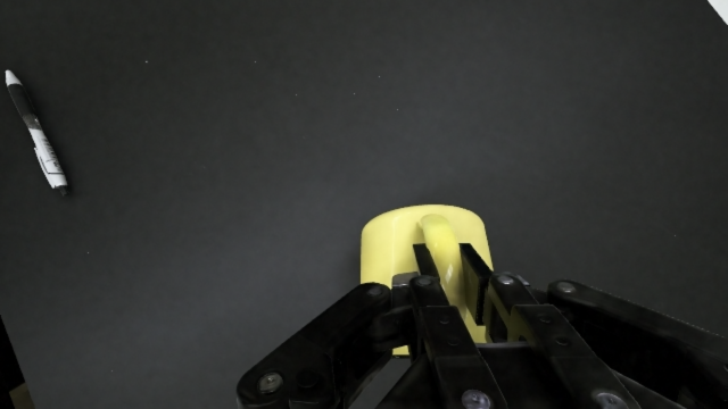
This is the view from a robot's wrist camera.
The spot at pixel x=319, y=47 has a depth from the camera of 32 centimetres.
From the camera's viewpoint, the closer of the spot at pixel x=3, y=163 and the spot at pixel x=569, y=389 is the spot at pixel x=569, y=389.
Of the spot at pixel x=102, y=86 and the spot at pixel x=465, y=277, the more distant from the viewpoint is the spot at pixel x=102, y=86.
